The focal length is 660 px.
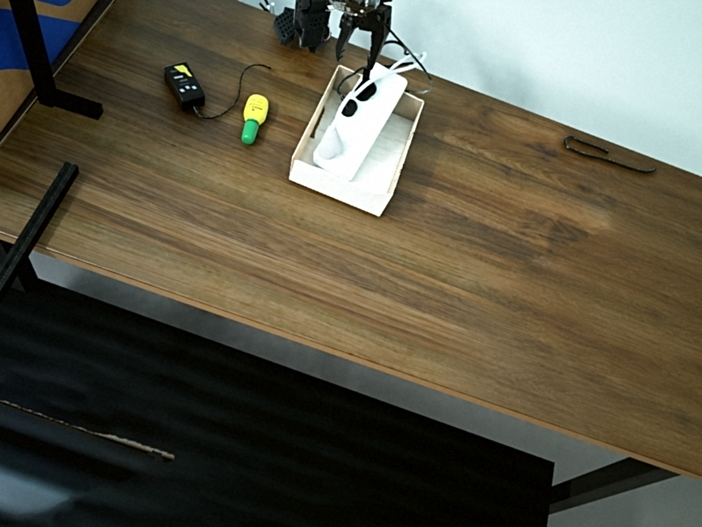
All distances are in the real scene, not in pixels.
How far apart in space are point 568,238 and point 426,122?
1.106 ft

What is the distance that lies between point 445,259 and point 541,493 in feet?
1.692

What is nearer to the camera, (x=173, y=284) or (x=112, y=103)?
(x=173, y=284)

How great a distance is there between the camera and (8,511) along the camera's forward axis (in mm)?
1060

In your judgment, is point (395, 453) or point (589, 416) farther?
point (395, 453)

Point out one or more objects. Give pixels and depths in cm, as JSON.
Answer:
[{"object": "yellow bottle", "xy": [258, 109], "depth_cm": 113.8}, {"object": "adapter", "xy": [178, 84], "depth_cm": 111.8}, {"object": "white plug", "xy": [334, 141], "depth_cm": 107.9}]

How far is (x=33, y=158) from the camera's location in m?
1.032

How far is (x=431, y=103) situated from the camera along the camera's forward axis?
1.266 metres

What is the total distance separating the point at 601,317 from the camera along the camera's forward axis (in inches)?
43.87

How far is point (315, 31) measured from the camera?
1.172m

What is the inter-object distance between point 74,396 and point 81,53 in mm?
602

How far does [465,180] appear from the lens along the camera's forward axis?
1194 millimetres

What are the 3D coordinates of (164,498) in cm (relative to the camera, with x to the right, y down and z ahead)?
(-31.6, 39.9, 111.8)

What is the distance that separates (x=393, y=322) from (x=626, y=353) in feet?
1.307

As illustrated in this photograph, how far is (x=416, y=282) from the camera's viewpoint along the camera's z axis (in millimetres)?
1071

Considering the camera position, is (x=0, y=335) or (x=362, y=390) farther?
(x=362, y=390)

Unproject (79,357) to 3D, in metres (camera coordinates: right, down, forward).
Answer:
(-0.495, 0.172, 1.198)

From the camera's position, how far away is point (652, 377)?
1.079 meters
